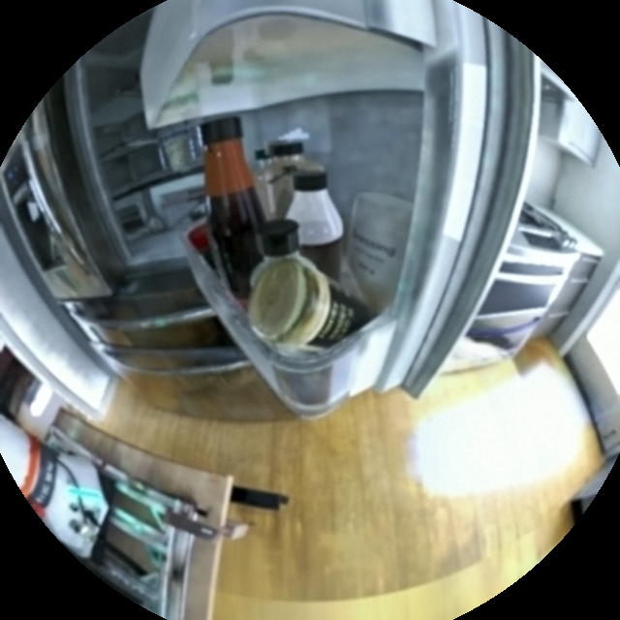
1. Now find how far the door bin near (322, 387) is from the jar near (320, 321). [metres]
0.059
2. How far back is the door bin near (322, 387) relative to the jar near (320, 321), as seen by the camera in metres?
0.027
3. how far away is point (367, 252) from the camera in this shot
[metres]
0.208
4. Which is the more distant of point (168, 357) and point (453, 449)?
point (453, 449)
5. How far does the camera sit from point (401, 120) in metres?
0.174
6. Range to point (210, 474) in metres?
0.321
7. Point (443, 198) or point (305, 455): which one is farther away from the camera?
point (305, 455)
